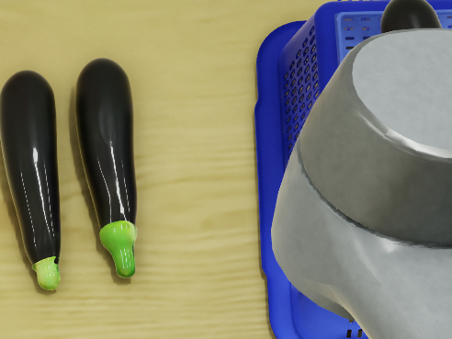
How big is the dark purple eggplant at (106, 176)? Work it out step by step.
Real span ≈ 14.5 cm
Opposite edges: (102, 57), (110, 253)
Apparent span = √((110 − 102)² + (253 − 57)²) = 196 px
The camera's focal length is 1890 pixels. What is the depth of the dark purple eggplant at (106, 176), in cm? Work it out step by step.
Distance from the camera = focal length × real span ÷ apparent span = 1890 × 14.5 ÷ 196 = 139.8 cm
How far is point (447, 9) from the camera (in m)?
1.31
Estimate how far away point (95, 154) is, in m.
1.34
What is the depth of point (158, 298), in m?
1.34
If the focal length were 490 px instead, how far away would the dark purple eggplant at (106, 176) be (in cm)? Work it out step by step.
Distance from the camera = focal length × real span ÷ apparent span = 490 × 14.5 ÷ 196 = 36.2 cm
